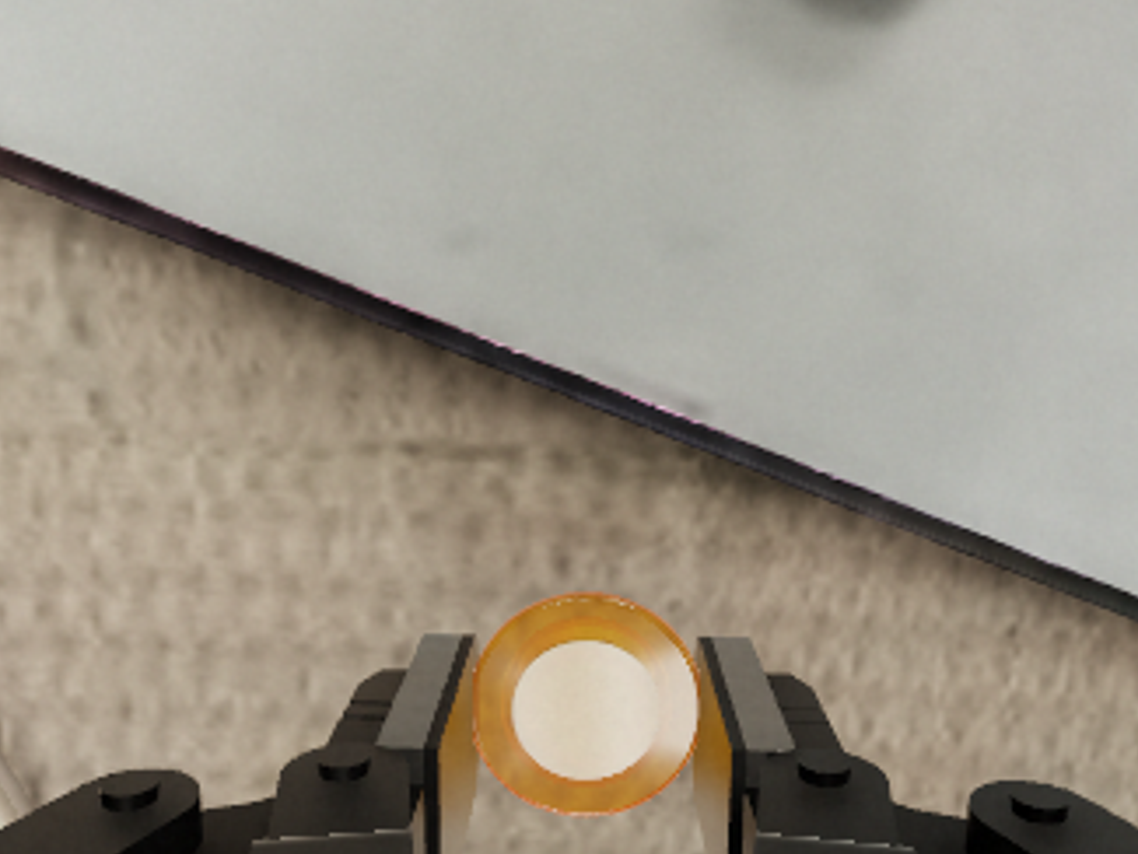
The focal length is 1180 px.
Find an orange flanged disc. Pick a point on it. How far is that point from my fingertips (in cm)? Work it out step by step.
Where the fingertips would meet: at (584, 725), depth ≈ 15.1 cm
Orange flanged disc: at (561, 680), depth ≈ 15.0 cm
Forward = object depth - fingertip depth = 15.0 - 15.1 = -0.1 cm
Right of the fingertips ≈ -0.3 cm
Down from the fingertips ≈ -0.6 cm
Straight-line distance = sqrt(forward^2 + right^2 + down^2) = sqrt((-0.1)^2 + (-0.3)^2 + (-0.6)^2) = 0.7 cm
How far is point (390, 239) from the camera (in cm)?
17.8
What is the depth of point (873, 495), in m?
0.184
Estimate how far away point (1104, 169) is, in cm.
17.7
